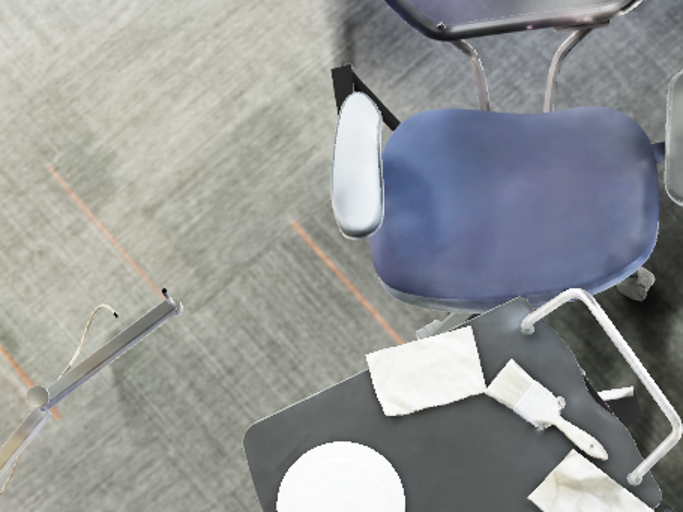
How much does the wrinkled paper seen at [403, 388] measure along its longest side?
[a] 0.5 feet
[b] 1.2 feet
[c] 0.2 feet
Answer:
[a]
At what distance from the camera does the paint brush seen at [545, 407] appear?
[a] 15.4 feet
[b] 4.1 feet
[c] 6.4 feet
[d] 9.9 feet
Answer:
[d]
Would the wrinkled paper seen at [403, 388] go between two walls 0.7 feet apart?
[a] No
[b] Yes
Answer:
[b]
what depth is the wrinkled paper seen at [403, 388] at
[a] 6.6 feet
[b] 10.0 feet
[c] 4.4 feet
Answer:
[b]
